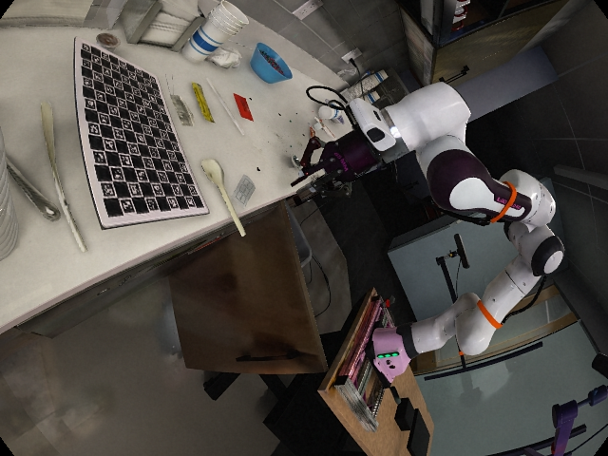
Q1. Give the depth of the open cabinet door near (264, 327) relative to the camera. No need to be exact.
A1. ~62cm.

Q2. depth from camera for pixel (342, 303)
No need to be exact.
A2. ~227cm.

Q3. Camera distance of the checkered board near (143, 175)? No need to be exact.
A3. ~26cm.

